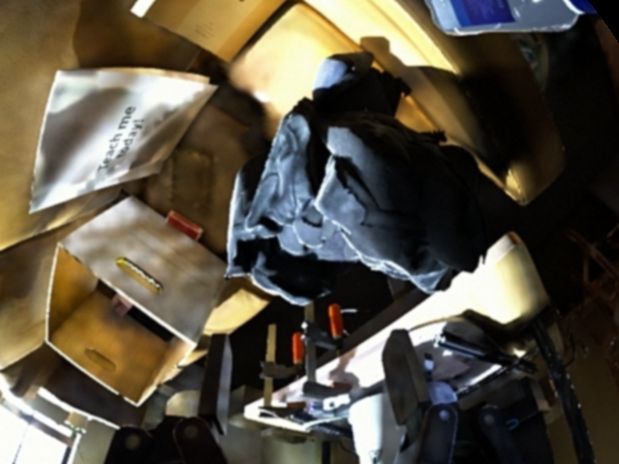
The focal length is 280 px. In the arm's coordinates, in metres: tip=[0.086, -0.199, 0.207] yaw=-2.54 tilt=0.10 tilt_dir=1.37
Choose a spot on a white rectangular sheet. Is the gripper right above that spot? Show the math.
White rectangular sheet: pixel (132, 141)
Going straight down, the gripper lands at: (304, 163)
Gap right in the image ≈ -0.268 m
Gap up in the image ≈ 0.007 m
Image right, in the arm's axes = (cos(yaw), sin(yaw)) = (cos(-2.54), sin(-2.54)) = (-0.824, -0.566)
Image up, in the arm's axes = (-sin(yaw), cos(yaw)) = (0.566, -0.824)
Move = gap right × image right + gap up × image up = -0.268 × (-0.824, -0.566) + 0.007 × (0.566, -0.824) = (0.225, 0.146) m
Goal = tip + move = (0.086, -0.199) + (0.225, 0.146) = (0.311, -0.053) m
Distance to move = √(0.225² + 0.146²) = 0.268 m
Lined up (within 0.02 m)? 0.268 ≥ 0.02, so no
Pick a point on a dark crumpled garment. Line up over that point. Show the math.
Dark crumpled garment: pixel (331, 206)
Going straight down, the gripper lands at: (304, 163)
Gap right in the image ≈ 0.020 m
Gap up in the image ≈ -0.006 m
Image right, in the arm's axes = (cos(yaw), sin(yaw)) = (cos(-2.54), sin(-2.54)) = (-0.824, -0.566)
Image up, in the arm's axes = (-sin(yaw), cos(yaw)) = (0.566, -0.824)
Move = gap right × image right + gap up × image up = 0.020 × (-0.824, -0.566) + (-0.006) × (0.566, -0.824) = (-0.020, -0.006) m
Goal = tip + move = (0.086, -0.199) + (-0.020, -0.006) = (0.066, -0.205) m
Distance to move = √((-0.020)² + (-0.006)²) = 0.021 m
Lined up before moving (within 0.02 m)? 0.021 ≥ 0.02, so no
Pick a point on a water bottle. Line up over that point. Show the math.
Water bottle: pixel (473, 14)
Going straight down, the gripper lands at: (304, 163)
Gap right in the image ≈ 0.115 m
Gap up in the image ≈ 0.169 m
Image right, in the arm's axes = (cos(yaw), sin(yaw)) = (cos(-2.54), sin(-2.54)) = (-0.824, -0.566)
Image up, in the arm's axes = (-sin(yaw), cos(yaw)) = (0.566, -0.824)
Move = gap right × image right + gap up × image up = 0.115 × (-0.824, -0.566) + 0.169 × (0.566, -0.824) = (0.001, -0.204) m
Goal = tip + move = (0.086, -0.199) + (0.001, -0.204) = (0.087, -0.403) m
Distance to move = √(0.001² + (-0.204)²) = 0.204 m
Lined up before moving (within 0.02 m)? 0.204 ≥ 0.02, so no
